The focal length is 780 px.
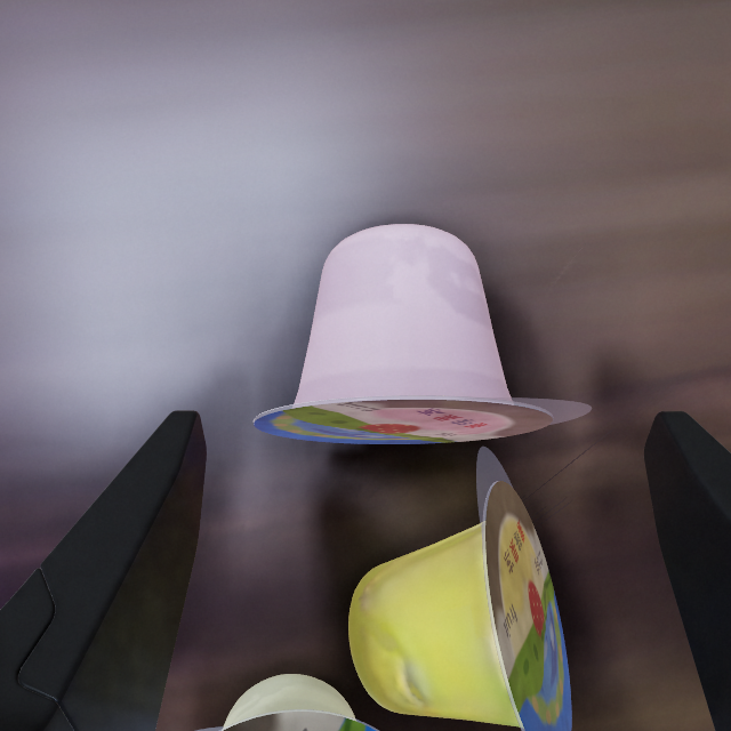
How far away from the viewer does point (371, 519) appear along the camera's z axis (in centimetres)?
15.9

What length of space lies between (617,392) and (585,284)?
23 millimetres

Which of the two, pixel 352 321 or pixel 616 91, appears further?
pixel 616 91

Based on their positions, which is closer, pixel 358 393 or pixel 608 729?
pixel 358 393

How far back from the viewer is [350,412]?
0.118 meters

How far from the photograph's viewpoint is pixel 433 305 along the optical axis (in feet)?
0.396

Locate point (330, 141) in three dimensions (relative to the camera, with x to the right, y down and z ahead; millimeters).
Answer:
(-6, -41, 145)

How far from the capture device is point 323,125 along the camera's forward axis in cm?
14.4

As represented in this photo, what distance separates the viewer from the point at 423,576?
0.452 ft

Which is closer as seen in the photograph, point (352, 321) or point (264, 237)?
point (352, 321)

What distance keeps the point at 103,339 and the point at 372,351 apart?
5.8cm

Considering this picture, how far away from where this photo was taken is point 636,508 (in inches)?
6.48

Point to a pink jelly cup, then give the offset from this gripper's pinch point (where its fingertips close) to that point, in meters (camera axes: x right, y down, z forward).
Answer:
(382, 283), offset (-0.007, -0.023, -0.004)

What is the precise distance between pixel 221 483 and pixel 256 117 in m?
0.070

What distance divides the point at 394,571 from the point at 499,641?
1.15 inches

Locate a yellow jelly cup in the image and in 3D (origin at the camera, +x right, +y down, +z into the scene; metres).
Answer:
(472, 632), at (0.017, 0.043, 0.127)

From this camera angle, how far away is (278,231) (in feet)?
0.481

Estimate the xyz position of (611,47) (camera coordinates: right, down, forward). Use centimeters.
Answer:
(4.6, -6.0, 14.7)

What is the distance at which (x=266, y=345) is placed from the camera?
5.92 inches
